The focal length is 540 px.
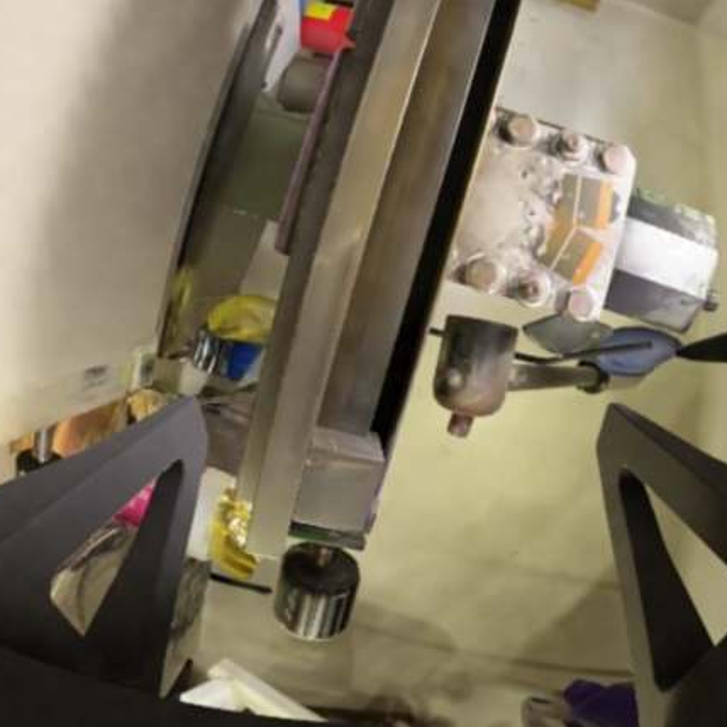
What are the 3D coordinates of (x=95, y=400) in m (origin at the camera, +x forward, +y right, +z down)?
(0.271, -0.146, 0.023)

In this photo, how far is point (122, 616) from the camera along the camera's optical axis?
9.3cm

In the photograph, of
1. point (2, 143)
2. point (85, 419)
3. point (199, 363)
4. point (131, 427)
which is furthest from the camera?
point (199, 363)

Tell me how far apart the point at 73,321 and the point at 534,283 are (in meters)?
0.202

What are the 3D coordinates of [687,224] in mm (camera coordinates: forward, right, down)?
(210, 148, -61)

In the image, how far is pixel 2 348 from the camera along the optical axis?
18.1 centimetres

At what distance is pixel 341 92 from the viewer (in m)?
0.153

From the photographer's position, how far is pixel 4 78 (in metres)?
0.131

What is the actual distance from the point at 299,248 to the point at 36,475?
111 mm

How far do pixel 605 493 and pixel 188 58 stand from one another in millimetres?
258

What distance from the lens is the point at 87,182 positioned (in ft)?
0.650

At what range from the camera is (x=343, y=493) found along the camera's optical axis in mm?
157

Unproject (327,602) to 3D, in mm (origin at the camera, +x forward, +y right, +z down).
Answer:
(182, -14, 86)

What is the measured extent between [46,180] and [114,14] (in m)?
0.070

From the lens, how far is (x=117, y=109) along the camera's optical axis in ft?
0.645

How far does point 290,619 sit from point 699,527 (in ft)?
0.509

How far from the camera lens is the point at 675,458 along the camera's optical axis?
0.079 m

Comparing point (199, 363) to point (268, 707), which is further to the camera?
point (199, 363)

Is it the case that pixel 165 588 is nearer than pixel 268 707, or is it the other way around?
pixel 165 588

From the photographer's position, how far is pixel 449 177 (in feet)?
0.514

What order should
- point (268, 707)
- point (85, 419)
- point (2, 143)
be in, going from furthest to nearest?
point (85, 419)
point (268, 707)
point (2, 143)

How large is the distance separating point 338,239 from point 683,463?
0.317 feet
